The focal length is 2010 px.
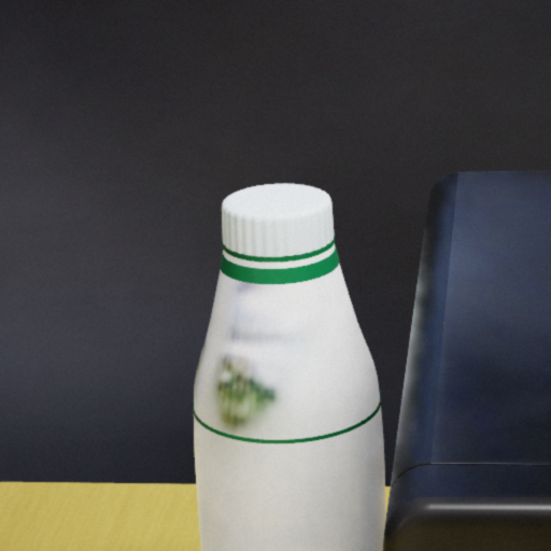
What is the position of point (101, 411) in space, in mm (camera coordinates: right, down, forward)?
(-87, 68, 1004)

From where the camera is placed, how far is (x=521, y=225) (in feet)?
1.969

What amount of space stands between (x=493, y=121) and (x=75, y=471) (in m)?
0.279

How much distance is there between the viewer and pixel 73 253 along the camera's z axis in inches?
37.95

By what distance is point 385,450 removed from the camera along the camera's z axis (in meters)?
1.016

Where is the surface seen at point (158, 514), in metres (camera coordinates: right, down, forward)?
(-0.051, 0.104, 0.873)

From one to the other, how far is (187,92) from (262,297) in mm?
300

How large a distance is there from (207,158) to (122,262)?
6.8 cm

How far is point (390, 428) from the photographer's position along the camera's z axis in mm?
1010

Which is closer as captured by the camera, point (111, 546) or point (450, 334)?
point (450, 334)

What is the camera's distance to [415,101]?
929 millimetres

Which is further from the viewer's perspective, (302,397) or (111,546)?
(111,546)

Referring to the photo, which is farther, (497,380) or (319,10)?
(319,10)

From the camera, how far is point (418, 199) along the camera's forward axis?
95.2cm

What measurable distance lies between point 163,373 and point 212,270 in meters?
0.062

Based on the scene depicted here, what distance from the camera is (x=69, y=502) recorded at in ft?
2.915

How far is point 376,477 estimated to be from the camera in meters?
0.671

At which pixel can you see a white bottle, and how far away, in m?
(308, 441), 0.648 m
